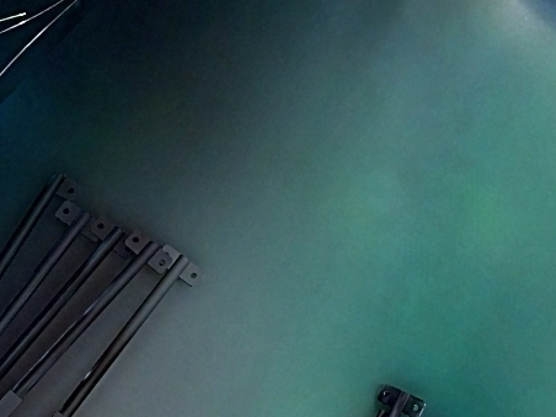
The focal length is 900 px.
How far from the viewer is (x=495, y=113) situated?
0.406 meters

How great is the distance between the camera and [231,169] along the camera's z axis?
36.7cm

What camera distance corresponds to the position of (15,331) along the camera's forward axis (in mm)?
333

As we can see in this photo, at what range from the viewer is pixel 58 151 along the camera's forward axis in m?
0.352

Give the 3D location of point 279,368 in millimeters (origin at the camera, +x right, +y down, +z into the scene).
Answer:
(1, 60, 352)

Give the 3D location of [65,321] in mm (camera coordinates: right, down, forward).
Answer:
(-74, 40, 337)

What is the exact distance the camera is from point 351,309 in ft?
1.197

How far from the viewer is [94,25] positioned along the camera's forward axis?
36.8 cm

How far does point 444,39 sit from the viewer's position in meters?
0.410

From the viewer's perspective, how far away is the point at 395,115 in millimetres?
393

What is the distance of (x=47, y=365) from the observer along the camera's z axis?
0.327m

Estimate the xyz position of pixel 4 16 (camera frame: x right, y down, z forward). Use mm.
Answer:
(-105, -75, 360)
